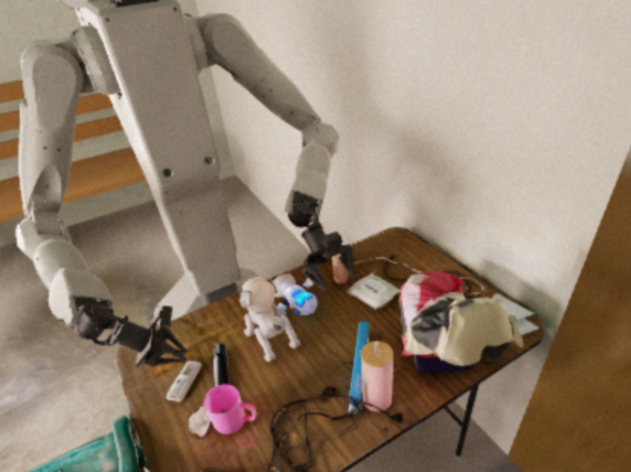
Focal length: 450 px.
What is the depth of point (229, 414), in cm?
104.3
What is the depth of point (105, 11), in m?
0.98
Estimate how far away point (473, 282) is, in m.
1.47
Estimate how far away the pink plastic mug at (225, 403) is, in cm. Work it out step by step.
Actual size ≈ 11.5 cm
Endpoints: (215, 386), (240, 427)
Size in the image = sqrt((240 - 215)^2 + (427 - 386)^2) = 48 px
Depth = focal length * actual size / size in the image = 450 * 11.5 / 48 = 107.8 cm
